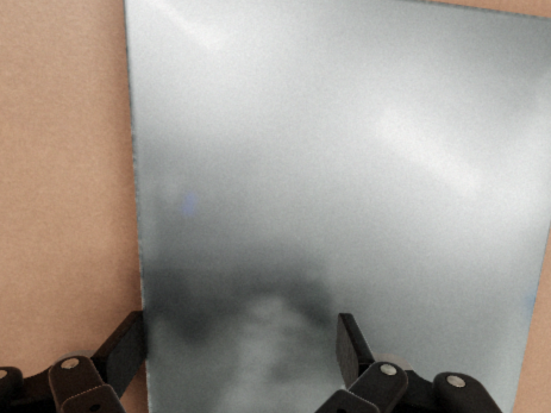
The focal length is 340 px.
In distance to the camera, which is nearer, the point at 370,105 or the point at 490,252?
the point at 370,105

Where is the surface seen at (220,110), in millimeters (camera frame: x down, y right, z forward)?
(-37, -21, 133)

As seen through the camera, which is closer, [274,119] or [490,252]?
[274,119]

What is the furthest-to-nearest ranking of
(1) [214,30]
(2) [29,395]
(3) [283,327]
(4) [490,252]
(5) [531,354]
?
(5) [531,354]
(4) [490,252]
(3) [283,327]
(1) [214,30]
(2) [29,395]

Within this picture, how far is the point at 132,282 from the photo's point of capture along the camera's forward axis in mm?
153

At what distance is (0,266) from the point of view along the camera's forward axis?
0.139 metres

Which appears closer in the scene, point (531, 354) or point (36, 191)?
point (36, 191)

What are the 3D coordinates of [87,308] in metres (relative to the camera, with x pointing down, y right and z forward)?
(0.047, -0.085, 0.150)

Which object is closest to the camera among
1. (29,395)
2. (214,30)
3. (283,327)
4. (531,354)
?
(29,395)

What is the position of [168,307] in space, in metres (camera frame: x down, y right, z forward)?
(0.043, -0.045, 0.141)

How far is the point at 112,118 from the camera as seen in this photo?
14.0 cm

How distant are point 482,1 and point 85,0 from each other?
0.177 meters

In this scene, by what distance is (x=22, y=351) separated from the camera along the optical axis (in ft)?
0.481

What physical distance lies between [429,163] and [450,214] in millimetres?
29

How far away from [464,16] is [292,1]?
0.077 meters

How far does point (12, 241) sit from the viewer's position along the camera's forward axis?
0.139m

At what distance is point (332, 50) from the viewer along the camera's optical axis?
139 mm

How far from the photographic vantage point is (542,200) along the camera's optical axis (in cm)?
17.7

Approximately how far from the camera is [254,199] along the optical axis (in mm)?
141

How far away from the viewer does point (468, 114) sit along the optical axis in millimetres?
158

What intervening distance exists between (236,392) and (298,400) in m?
0.032

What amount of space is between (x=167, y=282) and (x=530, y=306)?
0.646ft

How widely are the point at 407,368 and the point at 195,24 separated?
0.142 m
